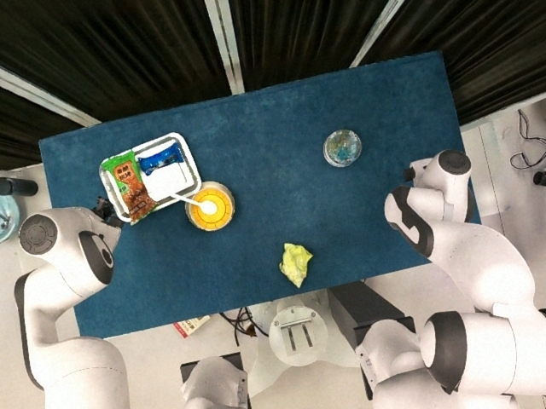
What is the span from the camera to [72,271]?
2.566ft

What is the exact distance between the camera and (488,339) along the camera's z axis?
0.611 meters

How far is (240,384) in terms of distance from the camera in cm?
123.7

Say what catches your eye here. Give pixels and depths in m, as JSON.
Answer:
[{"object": "dark flask", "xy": [18, 185], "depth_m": 1.802}, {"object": "blue snack packet", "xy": [176, 155], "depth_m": 1.239}, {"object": "white spoon", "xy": [209, 207], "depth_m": 1.217}, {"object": "clear plastic jar", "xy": [347, 144], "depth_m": 1.211}, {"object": "crumpled paper", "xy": [295, 267], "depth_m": 1.232}]

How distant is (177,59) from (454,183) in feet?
2.591

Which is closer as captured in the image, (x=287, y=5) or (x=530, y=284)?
(x=530, y=284)

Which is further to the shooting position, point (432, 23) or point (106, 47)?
point (432, 23)

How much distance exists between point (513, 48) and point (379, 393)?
2.919 ft

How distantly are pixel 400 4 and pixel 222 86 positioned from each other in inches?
25.66

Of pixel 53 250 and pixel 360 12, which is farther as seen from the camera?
pixel 360 12

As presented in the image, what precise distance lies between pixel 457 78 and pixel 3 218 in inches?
74.74

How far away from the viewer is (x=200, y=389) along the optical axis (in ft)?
3.483

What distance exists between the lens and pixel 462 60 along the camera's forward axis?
50.84 inches

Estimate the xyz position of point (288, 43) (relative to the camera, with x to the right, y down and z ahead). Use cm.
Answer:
(4.8, -48.9, 134.0)

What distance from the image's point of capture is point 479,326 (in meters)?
0.624

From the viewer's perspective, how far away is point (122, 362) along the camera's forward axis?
66.4 cm

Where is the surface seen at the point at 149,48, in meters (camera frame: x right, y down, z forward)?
(-0.306, -0.389, 1.102)

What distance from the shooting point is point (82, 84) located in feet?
3.789
